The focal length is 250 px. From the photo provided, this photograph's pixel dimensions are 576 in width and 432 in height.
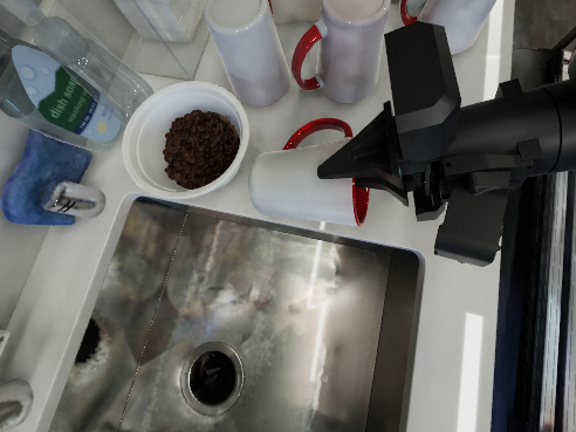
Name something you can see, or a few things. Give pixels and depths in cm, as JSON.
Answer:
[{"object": "red white mug", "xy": [285, 172], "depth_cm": 24.5}, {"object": "white bowl", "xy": [166, 102], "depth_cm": 33.8}, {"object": "blue sponge cloth", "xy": [27, 182], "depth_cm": 32.4}]

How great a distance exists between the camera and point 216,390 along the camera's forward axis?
508mm

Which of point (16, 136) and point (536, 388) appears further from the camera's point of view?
point (16, 136)

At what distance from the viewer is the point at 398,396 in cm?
30.7

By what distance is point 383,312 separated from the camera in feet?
1.459

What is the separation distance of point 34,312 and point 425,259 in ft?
1.643

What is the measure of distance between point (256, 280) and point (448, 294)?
32.4 cm

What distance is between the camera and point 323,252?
1.581 feet

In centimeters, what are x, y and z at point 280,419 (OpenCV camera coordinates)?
(-0.7, 34.6, 44.7)

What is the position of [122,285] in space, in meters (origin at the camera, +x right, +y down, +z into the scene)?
(-0.247, 0.104, 0.413)

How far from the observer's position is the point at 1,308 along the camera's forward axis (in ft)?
1.153

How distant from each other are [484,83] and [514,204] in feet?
0.567

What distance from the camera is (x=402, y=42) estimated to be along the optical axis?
0.386 feet

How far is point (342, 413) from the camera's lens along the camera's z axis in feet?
1.407

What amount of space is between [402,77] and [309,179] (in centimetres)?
12.6

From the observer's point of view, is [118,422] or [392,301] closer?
[392,301]

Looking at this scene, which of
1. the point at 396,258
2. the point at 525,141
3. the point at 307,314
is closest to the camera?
the point at 525,141

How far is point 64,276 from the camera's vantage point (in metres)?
0.364
